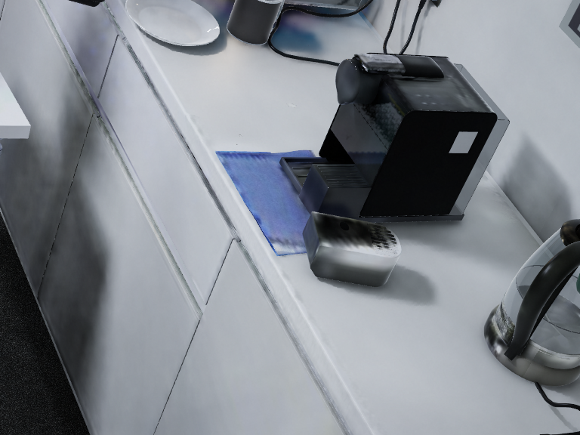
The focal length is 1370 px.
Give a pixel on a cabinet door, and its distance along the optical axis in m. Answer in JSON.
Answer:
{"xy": [107, 273], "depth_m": 2.747}

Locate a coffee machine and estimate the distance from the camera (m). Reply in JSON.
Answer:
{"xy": [439, 150], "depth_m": 2.303}

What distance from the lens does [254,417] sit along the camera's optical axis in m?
2.24

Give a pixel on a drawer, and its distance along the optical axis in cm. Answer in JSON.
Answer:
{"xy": [162, 146], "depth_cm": 252.7}

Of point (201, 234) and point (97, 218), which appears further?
point (97, 218)

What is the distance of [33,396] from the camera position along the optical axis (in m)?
3.03

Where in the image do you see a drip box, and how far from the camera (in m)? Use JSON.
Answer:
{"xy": [322, 232], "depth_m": 2.170}

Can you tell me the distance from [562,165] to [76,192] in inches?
40.62

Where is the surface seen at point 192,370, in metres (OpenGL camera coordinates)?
(-0.174, -0.271, -2.430)

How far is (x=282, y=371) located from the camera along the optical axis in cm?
216.3

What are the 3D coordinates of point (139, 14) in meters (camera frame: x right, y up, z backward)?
(-0.292, 0.393, -2.655)

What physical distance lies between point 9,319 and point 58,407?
284 mm

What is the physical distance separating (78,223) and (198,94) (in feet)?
1.72

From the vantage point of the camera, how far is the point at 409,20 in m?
2.84

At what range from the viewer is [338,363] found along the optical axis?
2.04 meters

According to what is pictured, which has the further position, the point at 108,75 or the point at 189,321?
the point at 108,75

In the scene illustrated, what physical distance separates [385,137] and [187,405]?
0.61 m

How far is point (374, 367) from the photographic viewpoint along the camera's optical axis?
6.753 feet

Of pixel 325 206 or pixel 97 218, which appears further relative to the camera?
pixel 97 218

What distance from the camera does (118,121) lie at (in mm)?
2695

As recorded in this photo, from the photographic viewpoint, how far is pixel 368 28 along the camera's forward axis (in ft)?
9.69
